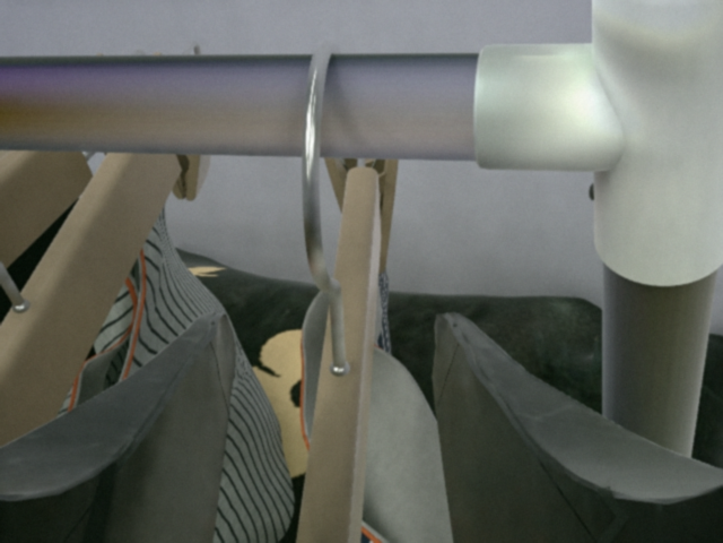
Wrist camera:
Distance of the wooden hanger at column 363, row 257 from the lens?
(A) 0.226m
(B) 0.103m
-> A
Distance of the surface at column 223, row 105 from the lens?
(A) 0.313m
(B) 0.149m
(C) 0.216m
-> B
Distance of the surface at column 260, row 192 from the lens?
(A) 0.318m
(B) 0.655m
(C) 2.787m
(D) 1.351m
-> B
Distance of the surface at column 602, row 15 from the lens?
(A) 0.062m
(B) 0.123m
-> B
